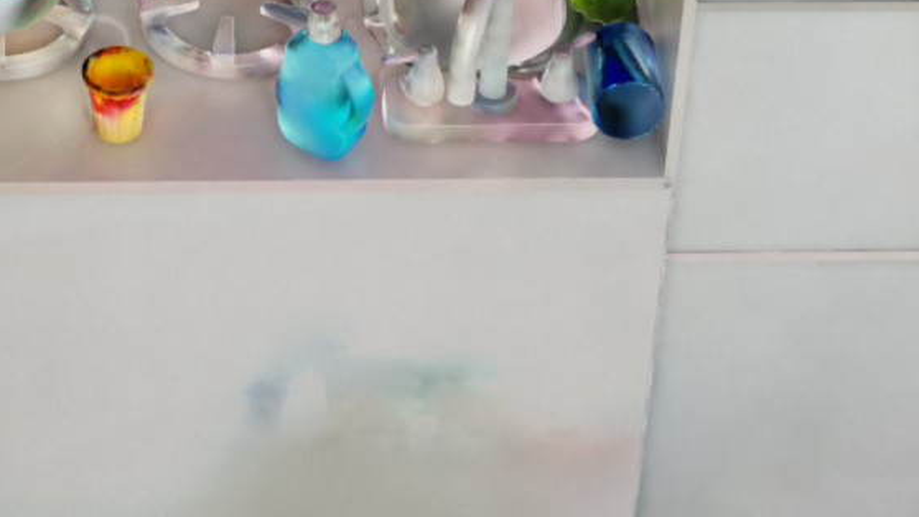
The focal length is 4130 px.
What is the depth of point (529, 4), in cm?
317.0
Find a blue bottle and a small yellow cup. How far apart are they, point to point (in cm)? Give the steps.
Blue bottle: at (336, 104), depth ≈ 294.0 cm
Small yellow cup: at (111, 94), depth ≈ 294.0 cm
Offset across the image ≈ 16.1 cm
Depth offset = 294.0 - 294.0 = 0.0 cm
Distance = √(offset across the image² + depth offset²) = √(16.1² + 0.0²) = 16.1 cm
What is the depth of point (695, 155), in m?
2.986
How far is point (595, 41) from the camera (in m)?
3.015
